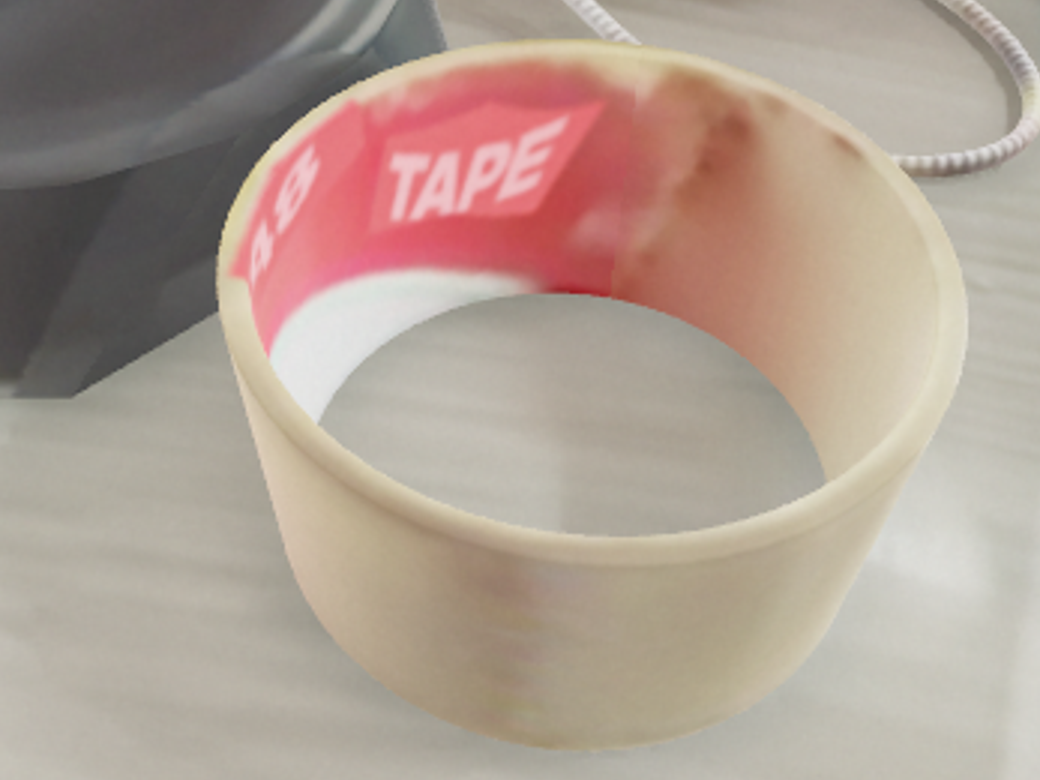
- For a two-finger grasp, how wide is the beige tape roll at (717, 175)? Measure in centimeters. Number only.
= 8.2
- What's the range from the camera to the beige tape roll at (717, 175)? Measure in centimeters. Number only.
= 15.4
